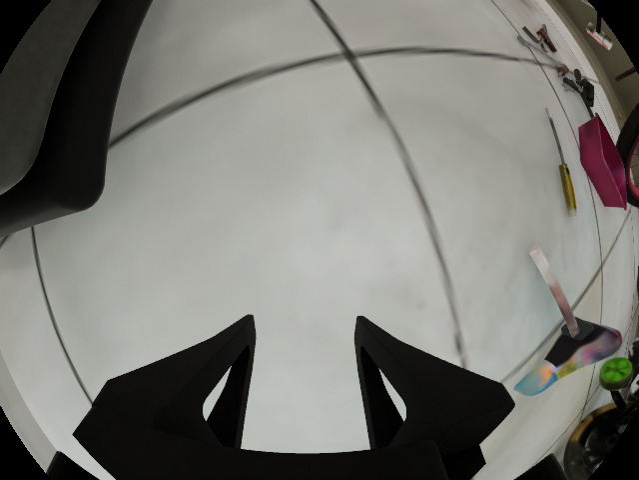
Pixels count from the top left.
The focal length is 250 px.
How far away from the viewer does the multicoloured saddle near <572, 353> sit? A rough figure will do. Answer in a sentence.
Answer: The z-distance from the camera to the multicoloured saddle near <572, 353> is 7in.
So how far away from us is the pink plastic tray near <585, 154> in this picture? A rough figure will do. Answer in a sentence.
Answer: In this image, the depth of the pink plastic tray near <585, 154> is roughly 10in.
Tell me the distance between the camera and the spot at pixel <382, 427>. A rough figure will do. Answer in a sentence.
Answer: The range from the camera to the spot at pixel <382, 427> is 3in.
